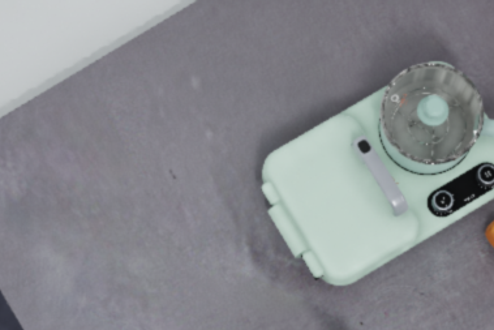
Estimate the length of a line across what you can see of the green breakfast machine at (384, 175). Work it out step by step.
Real span ≈ 25.1 cm
Endpoints: (345, 109), (423, 239)
Span in pixels = √((423 − 345)² + (239 − 109)²) = 152 px
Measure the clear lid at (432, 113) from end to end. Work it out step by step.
Real span ≈ 16.2 cm
Endpoints: (379, 113), (483, 113)
Span in pixels = 483 − 379 = 104 px
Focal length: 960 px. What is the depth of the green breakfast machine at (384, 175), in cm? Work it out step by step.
Distance from the camera = focal length × real span / span in pixels = 960 × 25.1 / 152 = 158.5 cm
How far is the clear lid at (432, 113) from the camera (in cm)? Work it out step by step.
Distance from the camera = focal length × real span / span in pixels = 960 × 16.2 / 104 = 149.5 cm
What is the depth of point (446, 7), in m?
1.67
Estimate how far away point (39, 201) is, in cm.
161.4
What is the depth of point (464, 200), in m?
1.56
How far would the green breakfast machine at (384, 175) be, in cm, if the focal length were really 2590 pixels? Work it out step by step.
Distance from the camera = focal length × real span / span in pixels = 2590 × 25.1 / 152 = 427.7 cm
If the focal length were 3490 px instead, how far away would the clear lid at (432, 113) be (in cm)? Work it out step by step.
Distance from the camera = focal length × real span / span in pixels = 3490 × 16.2 / 104 = 543.6 cm
